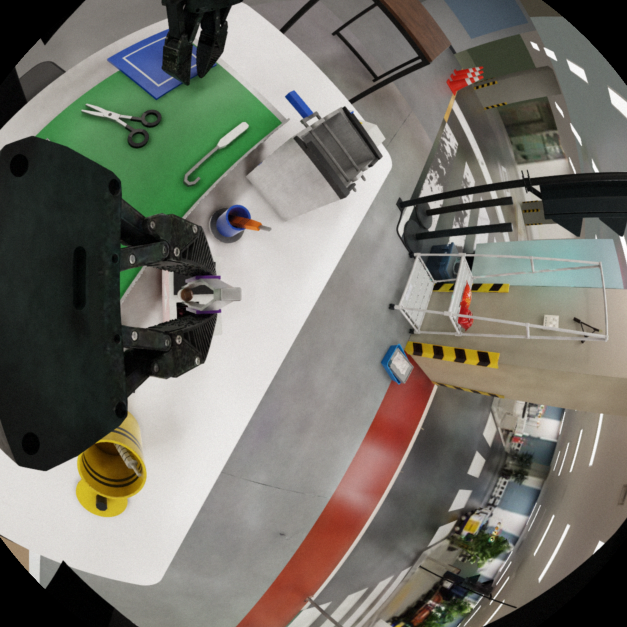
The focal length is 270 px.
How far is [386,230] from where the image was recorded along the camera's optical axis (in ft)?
6.225

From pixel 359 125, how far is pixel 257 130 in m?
0.153

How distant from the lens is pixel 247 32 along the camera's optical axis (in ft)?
1.099

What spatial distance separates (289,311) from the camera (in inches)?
17.88

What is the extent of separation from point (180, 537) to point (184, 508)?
0.080 metres

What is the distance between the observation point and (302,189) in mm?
346

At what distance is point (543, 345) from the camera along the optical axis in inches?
51.51

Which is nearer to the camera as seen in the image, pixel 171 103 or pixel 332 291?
pixel 171 103

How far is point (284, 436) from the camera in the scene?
4.657ft

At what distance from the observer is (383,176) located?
60.1 centimetres

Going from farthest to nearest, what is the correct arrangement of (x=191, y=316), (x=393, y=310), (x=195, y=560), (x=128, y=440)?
1. (x=393, y=310)
2. (x=195, y=560)
3. (x=128, y=440)
4. (x=191, y=316)

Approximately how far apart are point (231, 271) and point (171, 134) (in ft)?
0.715

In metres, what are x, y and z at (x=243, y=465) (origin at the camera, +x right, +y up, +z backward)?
(-0.383, -0.833, -1.258)

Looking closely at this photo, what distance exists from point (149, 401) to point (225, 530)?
4.901 feet

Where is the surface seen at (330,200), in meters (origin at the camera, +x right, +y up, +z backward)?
(0.023, 0.152, -0.338)

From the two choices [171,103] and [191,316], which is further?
[171,103]

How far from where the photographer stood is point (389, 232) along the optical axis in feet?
6.306
